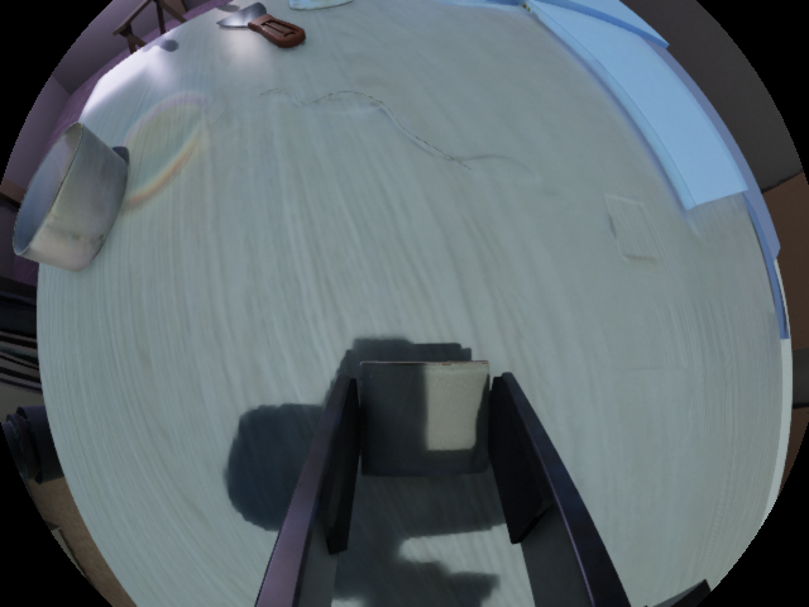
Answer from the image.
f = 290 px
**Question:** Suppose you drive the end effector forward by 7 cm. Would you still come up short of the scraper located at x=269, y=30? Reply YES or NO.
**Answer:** YES

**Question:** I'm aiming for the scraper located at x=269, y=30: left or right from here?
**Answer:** Left

